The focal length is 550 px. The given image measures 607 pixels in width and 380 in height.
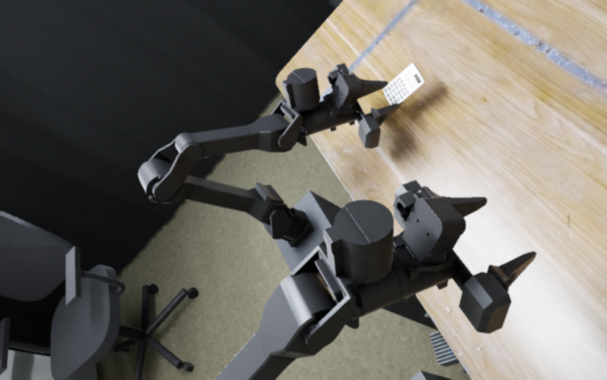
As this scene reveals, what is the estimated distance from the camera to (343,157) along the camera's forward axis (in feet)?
4.133

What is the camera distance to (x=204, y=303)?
277.5cm

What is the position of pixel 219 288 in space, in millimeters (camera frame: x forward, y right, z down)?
(2741, -417, 487)

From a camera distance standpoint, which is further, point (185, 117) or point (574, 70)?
point (185, 117)

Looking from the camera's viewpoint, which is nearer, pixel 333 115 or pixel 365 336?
pixel 333 115

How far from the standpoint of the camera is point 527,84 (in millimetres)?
1016

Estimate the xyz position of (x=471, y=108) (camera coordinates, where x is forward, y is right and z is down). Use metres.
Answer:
(1.078, 0.327, -0.158)

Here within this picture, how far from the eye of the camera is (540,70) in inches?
39.75

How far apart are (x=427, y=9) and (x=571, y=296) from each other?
0.719 m

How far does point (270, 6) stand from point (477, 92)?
1786 mm

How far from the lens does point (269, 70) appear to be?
284.3cm

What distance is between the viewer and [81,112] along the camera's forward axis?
8.612ft

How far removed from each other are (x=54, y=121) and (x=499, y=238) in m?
2.252

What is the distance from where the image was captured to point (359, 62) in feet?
4.405

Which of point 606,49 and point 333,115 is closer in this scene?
point 606,49

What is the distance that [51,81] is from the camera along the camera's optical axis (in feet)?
8.150

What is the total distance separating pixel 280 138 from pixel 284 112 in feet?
0.211
